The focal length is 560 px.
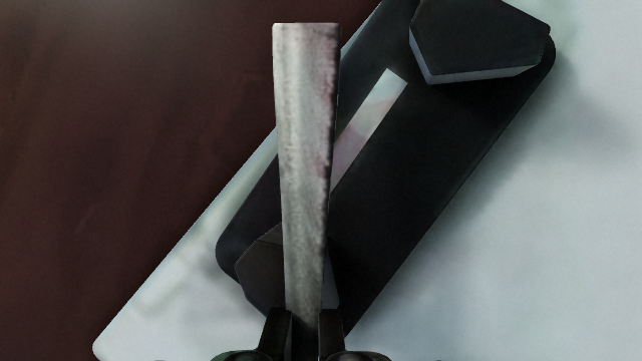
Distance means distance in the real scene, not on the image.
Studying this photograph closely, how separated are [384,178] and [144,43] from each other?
0.385 ft

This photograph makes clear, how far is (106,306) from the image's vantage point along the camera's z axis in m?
0.249

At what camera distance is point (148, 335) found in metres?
0.238

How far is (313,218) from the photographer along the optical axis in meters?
0.165

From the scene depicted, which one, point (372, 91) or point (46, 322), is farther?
point (46, 322)

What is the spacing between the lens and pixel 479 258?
0.698 ft

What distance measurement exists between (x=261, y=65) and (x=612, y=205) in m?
0.143

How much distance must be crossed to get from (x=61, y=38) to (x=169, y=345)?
0.139 metres

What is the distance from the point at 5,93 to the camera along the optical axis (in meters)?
0.249

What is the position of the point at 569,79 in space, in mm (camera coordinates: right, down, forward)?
(89, -36, 203)

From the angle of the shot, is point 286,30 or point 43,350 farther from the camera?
point 43,350

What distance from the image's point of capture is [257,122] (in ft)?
0.757

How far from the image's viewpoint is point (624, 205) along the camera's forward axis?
20.3cm

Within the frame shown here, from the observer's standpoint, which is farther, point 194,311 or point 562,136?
point 194,311

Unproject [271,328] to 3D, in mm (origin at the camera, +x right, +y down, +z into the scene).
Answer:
(-13, 40, 151)

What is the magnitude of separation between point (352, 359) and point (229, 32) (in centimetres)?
15.1

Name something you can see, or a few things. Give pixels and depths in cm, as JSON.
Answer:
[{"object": "metal utensil", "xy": [304, 62], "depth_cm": 16.3}]

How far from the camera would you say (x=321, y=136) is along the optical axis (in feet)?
0.536
